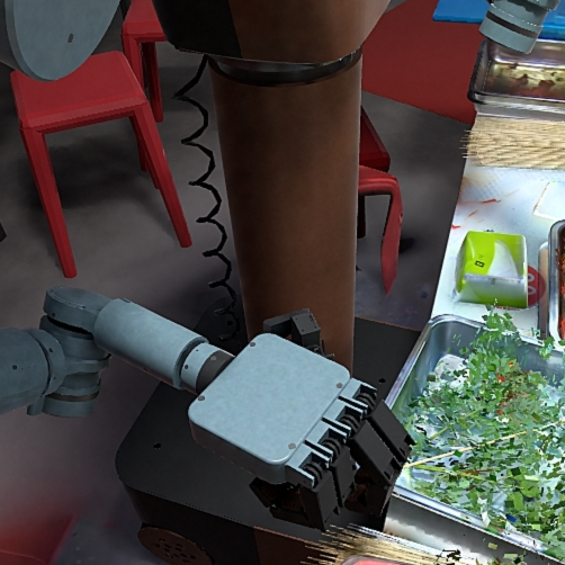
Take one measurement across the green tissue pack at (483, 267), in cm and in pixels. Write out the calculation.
Actual size ≈ 9.7 cm
Edges: (455, 264), (527, 273)
Apparent size = √((527 - 455)² + (273 - 264)²) = 73 px
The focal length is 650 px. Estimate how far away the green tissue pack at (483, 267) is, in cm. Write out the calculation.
Distance from the camera = focal length · actual size / apparent size = 650 · 9.7 / 73 = 86.4 cm
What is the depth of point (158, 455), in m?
1.035
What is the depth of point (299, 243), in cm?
73.8
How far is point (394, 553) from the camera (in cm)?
62.2
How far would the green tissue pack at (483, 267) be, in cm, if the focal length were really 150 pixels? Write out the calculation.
Distance from the camera = focal length · actual size / apparent size = 150 · 9.7 / 73 = 19.9 cm
